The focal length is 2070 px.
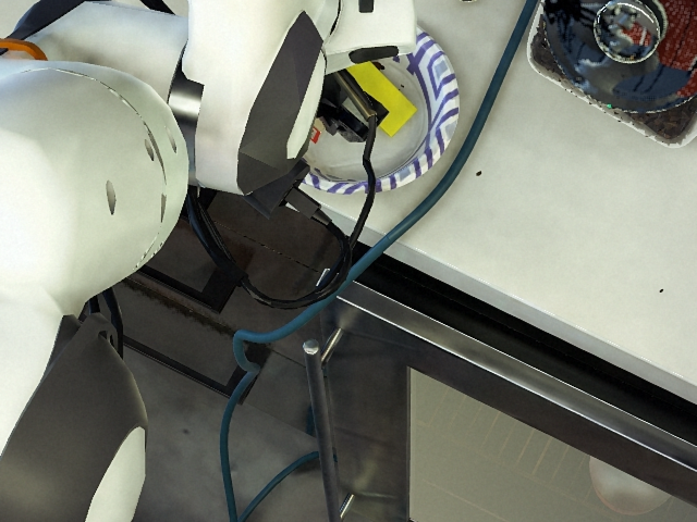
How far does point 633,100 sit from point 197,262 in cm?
57.4

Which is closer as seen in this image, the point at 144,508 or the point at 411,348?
the point at 411,348

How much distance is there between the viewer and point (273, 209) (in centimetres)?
131.7

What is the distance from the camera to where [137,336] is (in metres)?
2.25

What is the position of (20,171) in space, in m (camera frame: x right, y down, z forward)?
(-0.138, -0.038, 0.874)

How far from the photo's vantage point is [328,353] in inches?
64.08

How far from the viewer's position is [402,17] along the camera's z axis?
130.2 cm

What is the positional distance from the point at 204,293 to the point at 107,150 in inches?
37.50

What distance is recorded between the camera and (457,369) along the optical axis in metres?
1.58

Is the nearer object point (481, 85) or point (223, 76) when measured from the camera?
point (223, 76)

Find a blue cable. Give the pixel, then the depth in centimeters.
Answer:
(251, 375), 190.4 centimeters

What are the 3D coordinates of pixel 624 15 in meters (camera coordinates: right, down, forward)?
(0.184, -0.164, 1.383)

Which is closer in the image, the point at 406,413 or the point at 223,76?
the point at 223,76

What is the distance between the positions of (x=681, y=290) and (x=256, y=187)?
415 mm

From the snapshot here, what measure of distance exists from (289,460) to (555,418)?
83.1 centimetres

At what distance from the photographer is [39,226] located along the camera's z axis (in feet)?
2.87

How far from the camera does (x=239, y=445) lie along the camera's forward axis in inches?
93.14

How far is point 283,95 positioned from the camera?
1.19 meters
